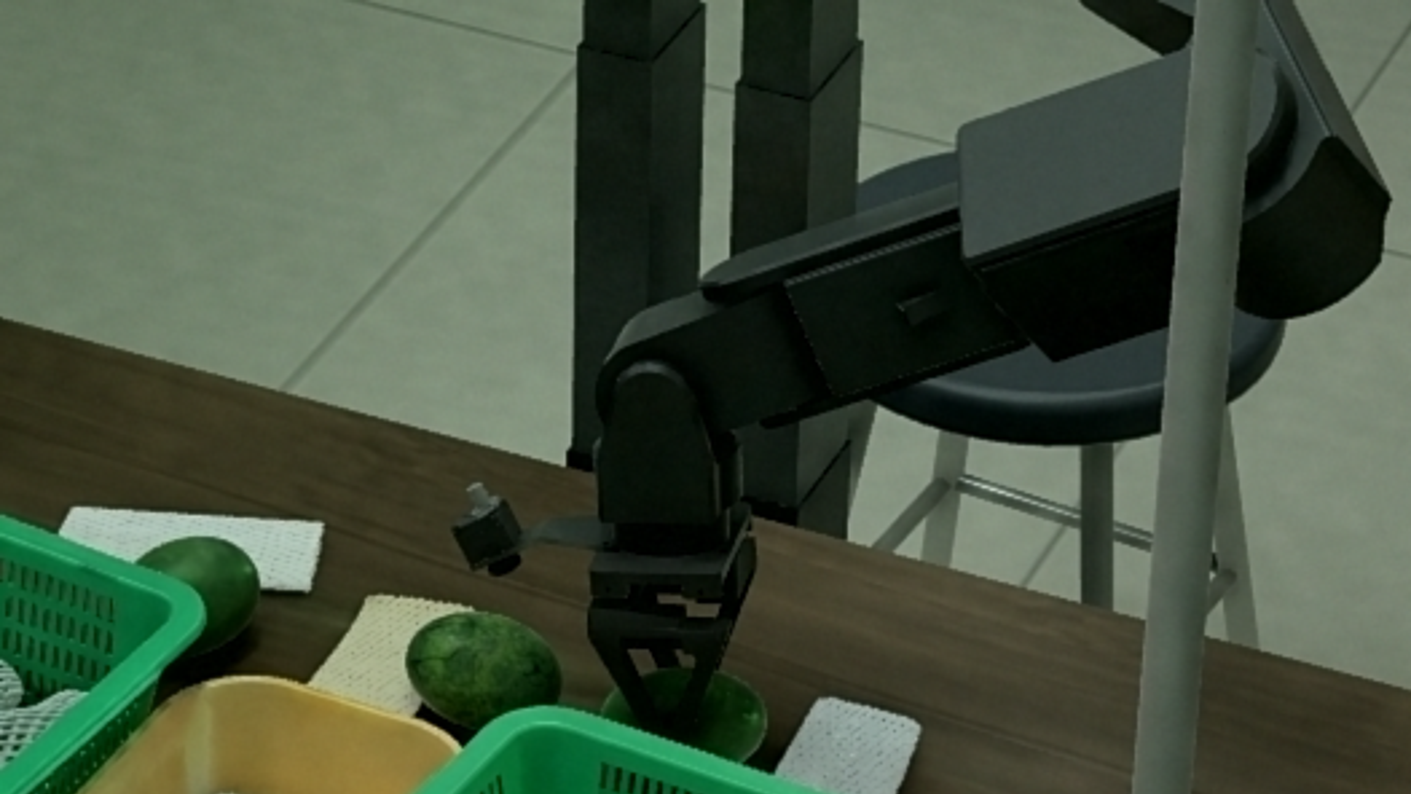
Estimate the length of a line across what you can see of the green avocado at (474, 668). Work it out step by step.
Actual size ~ 6.9 cm
Edge pixels: (415, 689), (547, 643)
Apparent size = sqrt((547 - 415)**2 + (689 - 643)**2) = 140 px
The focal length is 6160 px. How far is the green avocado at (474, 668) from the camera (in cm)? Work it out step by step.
Distance = focal length * actual size / apparent size = 6160 * 6.9 / 140 = 303.6 cm
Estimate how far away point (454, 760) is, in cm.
286.7
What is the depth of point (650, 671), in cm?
301.8
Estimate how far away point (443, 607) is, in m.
3.133
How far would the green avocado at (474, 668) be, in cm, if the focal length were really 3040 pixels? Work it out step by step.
Distance = focal length * actual size / apparent size = 3040 * 6.9 / 140 = 149.8 cm
